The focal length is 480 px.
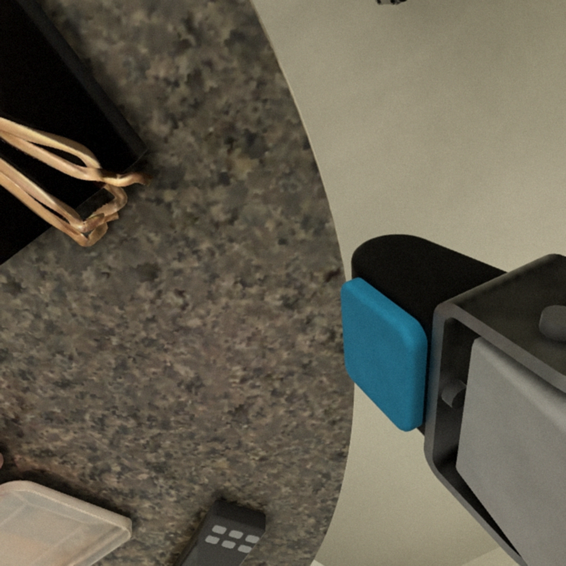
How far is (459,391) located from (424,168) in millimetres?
979

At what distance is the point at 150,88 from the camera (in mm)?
206

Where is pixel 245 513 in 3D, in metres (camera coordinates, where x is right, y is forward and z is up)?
(-0.026, 0.341, -0.163)

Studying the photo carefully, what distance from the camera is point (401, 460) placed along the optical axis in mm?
1414

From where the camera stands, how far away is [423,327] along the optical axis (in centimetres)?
6.7

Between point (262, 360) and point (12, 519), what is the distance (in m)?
0.223

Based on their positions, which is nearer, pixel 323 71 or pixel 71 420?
pixel 71 420

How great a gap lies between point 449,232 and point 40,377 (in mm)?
931

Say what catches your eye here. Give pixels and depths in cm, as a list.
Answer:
- black remote control [228, 539]: 34.1 cm

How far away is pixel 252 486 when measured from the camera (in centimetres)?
33.6

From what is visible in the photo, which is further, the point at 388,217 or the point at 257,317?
the point at 388,217

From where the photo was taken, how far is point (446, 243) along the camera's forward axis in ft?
3.486

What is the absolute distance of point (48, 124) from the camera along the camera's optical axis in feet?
0.641

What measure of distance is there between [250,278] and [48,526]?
0.831ft

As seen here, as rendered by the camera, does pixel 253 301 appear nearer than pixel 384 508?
Yes

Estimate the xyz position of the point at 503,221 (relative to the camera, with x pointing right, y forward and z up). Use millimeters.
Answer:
(475, 1038, 133)

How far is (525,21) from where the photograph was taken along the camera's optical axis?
848mm

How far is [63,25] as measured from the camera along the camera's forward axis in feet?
0.635
